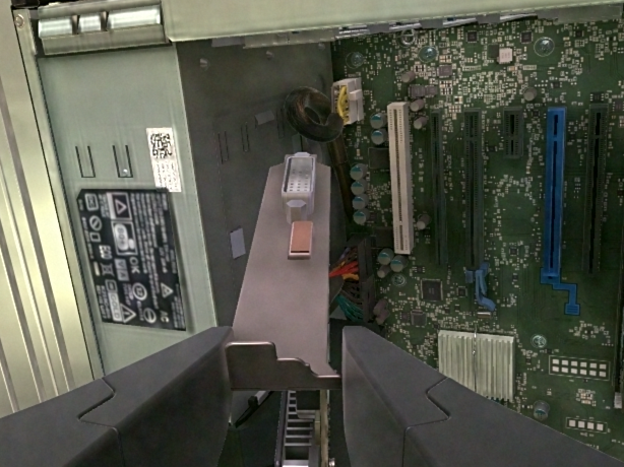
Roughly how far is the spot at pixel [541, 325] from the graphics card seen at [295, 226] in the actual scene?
25.7 centimeters
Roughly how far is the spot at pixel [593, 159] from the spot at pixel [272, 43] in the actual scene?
17.0 centimeters
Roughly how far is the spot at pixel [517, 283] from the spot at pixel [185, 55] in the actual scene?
22.6 centimeters
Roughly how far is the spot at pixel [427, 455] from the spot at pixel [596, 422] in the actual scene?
36.1 centimeters
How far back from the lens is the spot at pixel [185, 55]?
24.3 centimeters
